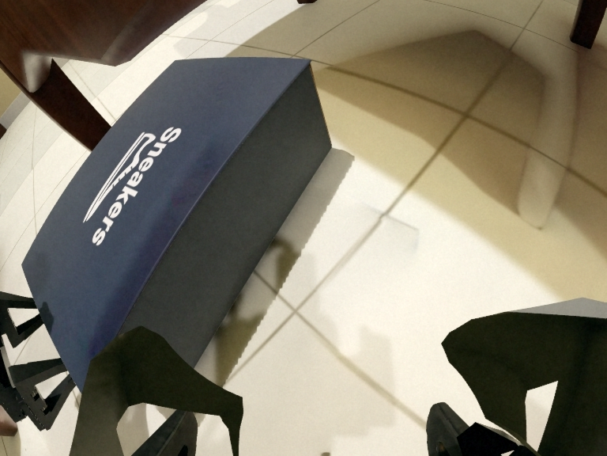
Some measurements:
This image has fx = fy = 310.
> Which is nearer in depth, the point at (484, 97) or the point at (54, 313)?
the point at (54, 313)
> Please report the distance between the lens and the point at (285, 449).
around 20.5cm
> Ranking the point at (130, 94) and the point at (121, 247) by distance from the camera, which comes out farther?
the point at (130, 94)
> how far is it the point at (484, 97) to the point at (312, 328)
around 33.8cm
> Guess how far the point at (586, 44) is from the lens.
around 30.7cm
